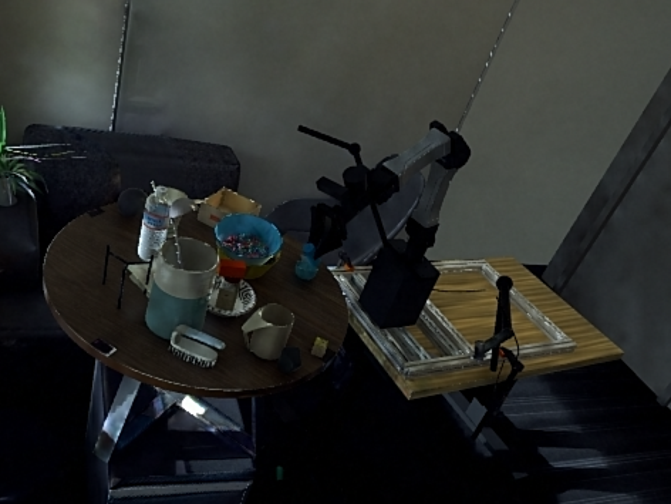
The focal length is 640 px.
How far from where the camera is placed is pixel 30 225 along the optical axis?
2310 mm

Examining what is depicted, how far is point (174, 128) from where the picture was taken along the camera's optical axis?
9.432 feet

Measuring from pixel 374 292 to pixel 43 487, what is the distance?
129.3cm

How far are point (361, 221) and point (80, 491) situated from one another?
6.198ft

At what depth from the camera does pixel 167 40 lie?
2.637 m

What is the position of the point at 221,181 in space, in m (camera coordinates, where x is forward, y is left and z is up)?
(2.902, 0.521, 0.319)

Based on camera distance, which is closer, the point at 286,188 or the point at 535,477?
the point at 535,477

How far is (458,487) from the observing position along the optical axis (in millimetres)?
2699

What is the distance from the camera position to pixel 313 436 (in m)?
2.378

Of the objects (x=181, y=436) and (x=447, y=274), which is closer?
(x=181, y=436)

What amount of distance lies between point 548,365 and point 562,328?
11.18 inches

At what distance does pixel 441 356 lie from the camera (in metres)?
2.078

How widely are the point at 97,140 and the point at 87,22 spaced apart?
18.34 inches

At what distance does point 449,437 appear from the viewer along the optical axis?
2932 millimetres

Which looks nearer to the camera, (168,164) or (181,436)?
(181,436)

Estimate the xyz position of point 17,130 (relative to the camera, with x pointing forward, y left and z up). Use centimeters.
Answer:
(260.9, 133.5, 51.3)

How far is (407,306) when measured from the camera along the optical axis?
2.032 metres

